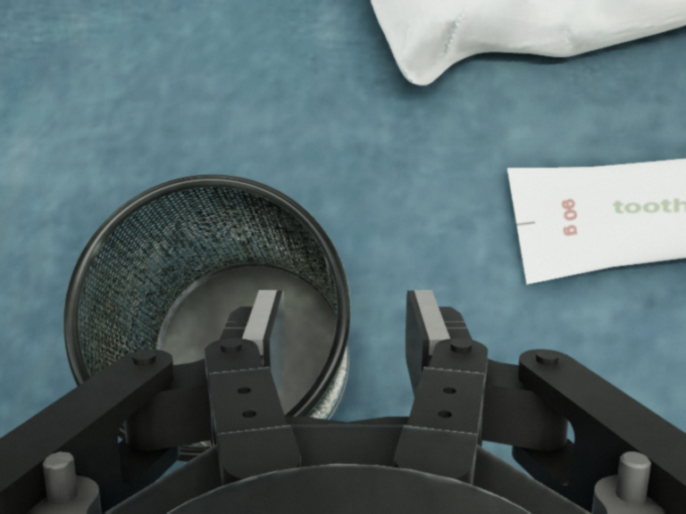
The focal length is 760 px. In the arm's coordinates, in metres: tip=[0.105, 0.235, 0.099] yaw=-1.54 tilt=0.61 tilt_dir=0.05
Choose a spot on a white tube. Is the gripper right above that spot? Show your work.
White tube: at (618, 211)
Going straight down, the gripper lands at: (345, 341)
Error right in the picture ≈ 0.117 m
Error up in the picture ≈ 0.071 m
Picture right, in the arm's axes = (cos(yaw), sin(yaw)) = (cos(-1.54), sin(-1.54)) = (0.031, -1.000)
Picture up, in the arm's axes = (-sin(yaw), cos(yaw)) = (1.000, 0.031)
Move = error right × picture right + error up × picture up = 0.117 × (0.031, -1.000) + 0.071 × (1.000, 0.031) = (0.075, -0.115) m
New position = tip + move = (0.105, 0.235) + (0.075, -0.115) = (0.180, 0.120) m
Distance to move = √(0.075² + (-0.115)²) = 0.137 m
Lined up (within 0.02 m)? 0.137 ≥ 0.02, so no
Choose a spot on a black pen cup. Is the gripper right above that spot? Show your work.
Black pen cup: at (320, 330)
Going straight down, the gripper lands at: (345, 341)
Error right in the picture ≈ -0.011 m
Error up in the picture ≈ 0.022 m
Picture right, in the arm's axes = (cos(yaw), sin(yaw)) = (cos(-1.54), sin(-1.54)) = (0.031, -1.000)
Picture up, in the arm's axes = (-sin(yaw), cos(yaw)) = (1.000, 0.031)
Move = error right × picture right + error up × picture up = -0.011 × (0.031, -1.000) + 0.022 × (1.000, 0.031) = (0.022, 0.012) m
New position = tip + move = (0.105, 0.235) + (0.022, 0.012) = (0.127, 0.247) m
Distance to move = √(0.022² + 0.012²) = 0.025 m
Lined up (within 0.02 m)? 0.025 ≥ 0.02, so no
